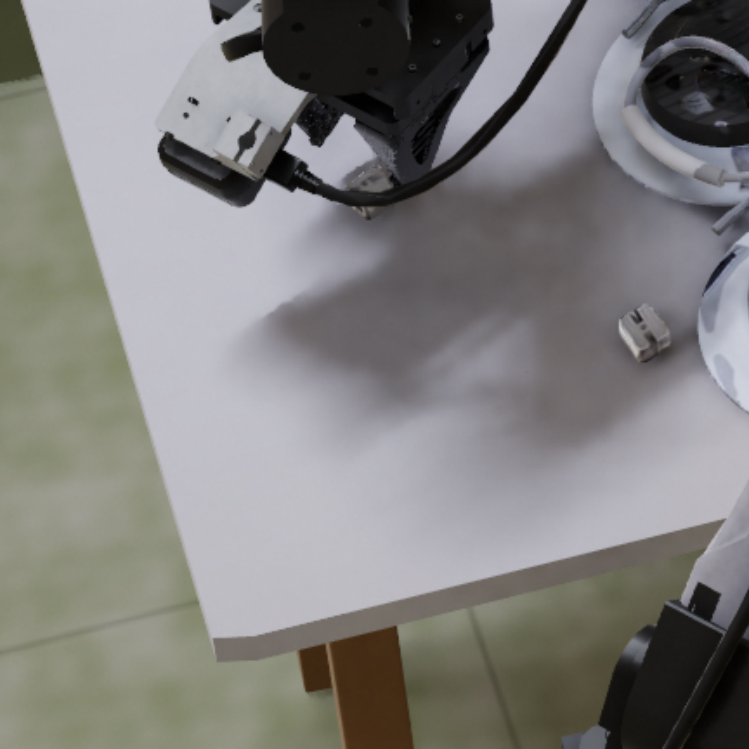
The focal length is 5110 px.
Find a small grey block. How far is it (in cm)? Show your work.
Location: (656, 337)
Edge pixels: (629, 312), (659, 353)
Span in the image = sqrt((659 - 629)**2 + (353 - 312)**2) = 51 px
True span ~ 2.1 cm
Distance from the camera = focal length * true span / span in the image = 5110 * 2.1 / 51 = 210.4 cm
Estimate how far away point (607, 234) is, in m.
2.16
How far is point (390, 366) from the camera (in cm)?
211.4
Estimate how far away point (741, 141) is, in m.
2.16
